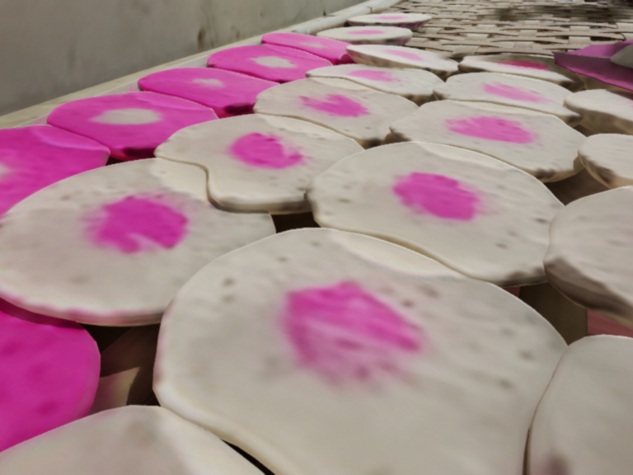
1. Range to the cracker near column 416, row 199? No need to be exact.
15 cm
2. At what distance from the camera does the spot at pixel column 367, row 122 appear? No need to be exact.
22 cm
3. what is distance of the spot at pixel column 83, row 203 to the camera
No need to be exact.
15 cm
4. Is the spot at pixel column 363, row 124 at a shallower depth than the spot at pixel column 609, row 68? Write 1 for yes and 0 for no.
1
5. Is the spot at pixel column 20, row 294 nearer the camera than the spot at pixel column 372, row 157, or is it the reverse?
the spot at pixel column 20, row 294
